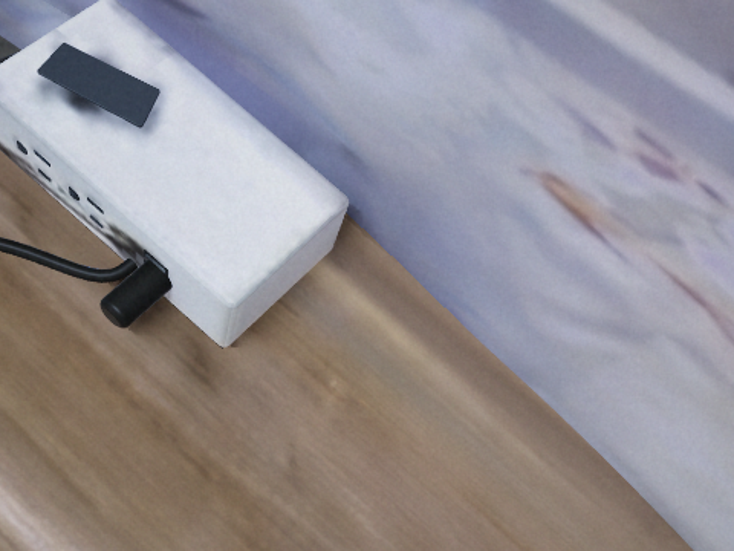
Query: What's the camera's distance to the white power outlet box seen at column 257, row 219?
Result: around 400 millimetres
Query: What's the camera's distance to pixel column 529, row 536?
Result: around 415 millimetres
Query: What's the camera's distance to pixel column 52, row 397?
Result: around 403 millimetres
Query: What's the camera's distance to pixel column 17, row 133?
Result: around 411 millimetres
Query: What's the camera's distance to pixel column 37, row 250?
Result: around 422 millimetres
